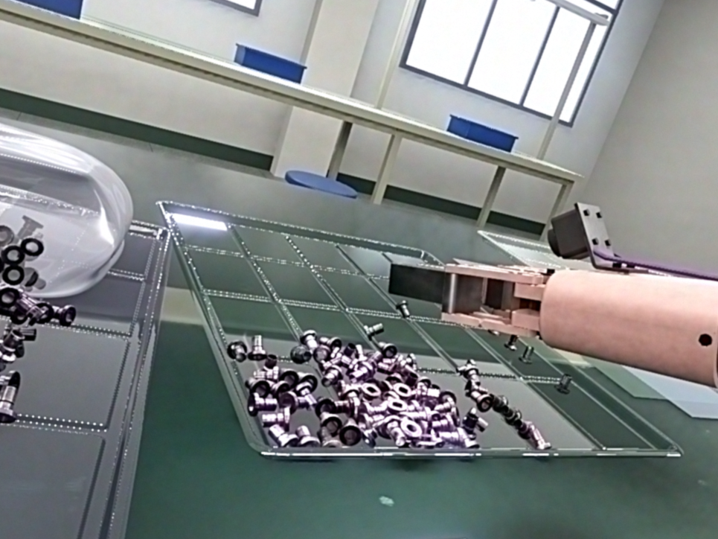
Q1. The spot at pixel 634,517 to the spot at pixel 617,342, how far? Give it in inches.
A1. 3.0 inches or so.

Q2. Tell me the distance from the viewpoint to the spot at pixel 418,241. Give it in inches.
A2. Approximately 25.8 inches.

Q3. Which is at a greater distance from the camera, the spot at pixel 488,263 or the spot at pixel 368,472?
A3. The spot at pixel 488,263.

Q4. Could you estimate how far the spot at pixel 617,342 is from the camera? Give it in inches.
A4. Approximately 11.0 inches.

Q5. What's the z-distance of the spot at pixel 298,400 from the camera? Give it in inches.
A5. Roughly 10.4 inches from the viewpoint.

